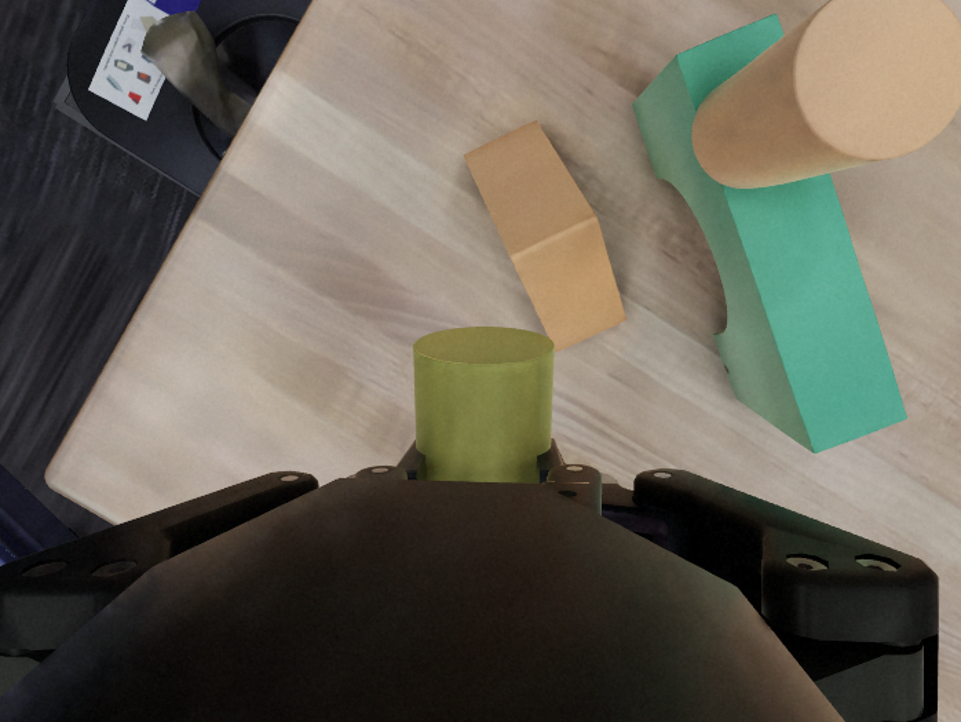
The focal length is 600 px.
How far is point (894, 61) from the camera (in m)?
0.130
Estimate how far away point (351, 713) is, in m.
0.022
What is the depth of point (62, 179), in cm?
124.3
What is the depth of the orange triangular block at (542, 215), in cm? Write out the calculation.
Actual size ≈ 10.2 cm
Endpoints: (504, 135), (599, 333)
Size in the image = sqrt((599 - 504)^2 + (333 - 135)^2) = 220 px
Depth = focal length * actual size / size in the image = 600 * 10.2 / 220 = 27.8 cm
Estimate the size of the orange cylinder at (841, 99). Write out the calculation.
Actual size ≈ 7.3 cm
Endpoints: (729, 186), (954, 13)
Size in the image = sqrt((954 - 729)^2 + (186 - 13)^2) = 284 px
